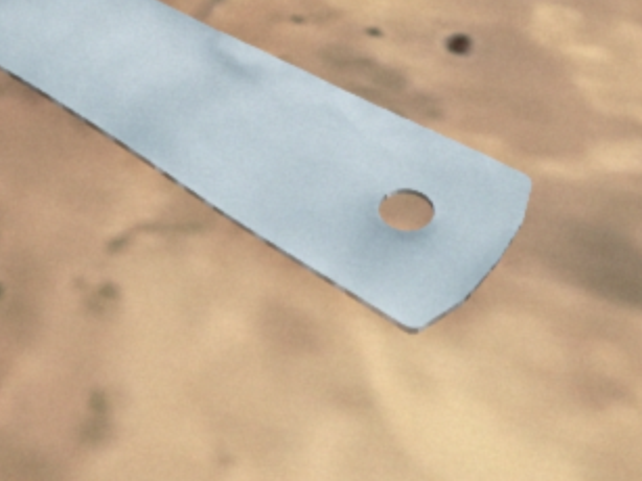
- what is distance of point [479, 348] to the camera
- 10.9 centimetres
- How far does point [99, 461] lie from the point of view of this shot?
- 10.2 centimetres
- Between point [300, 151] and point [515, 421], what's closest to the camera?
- point [515, 421]
